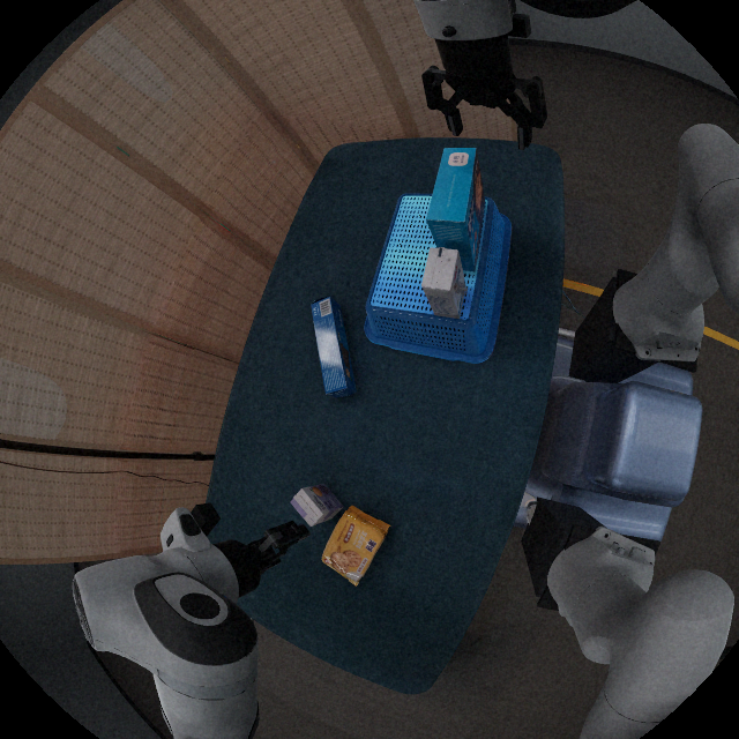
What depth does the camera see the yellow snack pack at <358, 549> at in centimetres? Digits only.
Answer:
51.8
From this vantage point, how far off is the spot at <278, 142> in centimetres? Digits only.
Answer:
109.2
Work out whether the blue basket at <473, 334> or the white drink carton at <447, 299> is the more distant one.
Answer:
blue basket
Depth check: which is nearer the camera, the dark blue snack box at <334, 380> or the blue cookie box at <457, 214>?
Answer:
blue cookie box
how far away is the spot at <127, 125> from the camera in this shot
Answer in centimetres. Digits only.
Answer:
57.6
